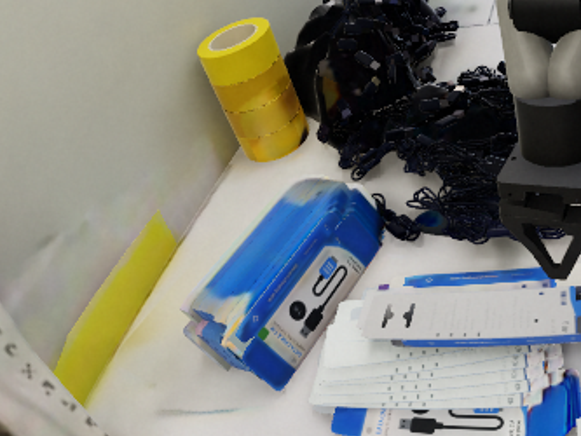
The image puts the surface at (147, 75) at a depth of 29 inches.
Of the surface at (23, 360) and the surface at (341, 187), the one farther from the camera is the surface at (341, 187).
Of the surface at (536, 330) and the surface at (102, 245), the one with the larger depth is the surface at (102, 245).
Depth-wise, of the surface at (421, 16) and the surface at (11, 122), the nearer is the surface at (11, 122).
The surface at (23, 360) and the surface at (536, 330) are 20 inches apart.
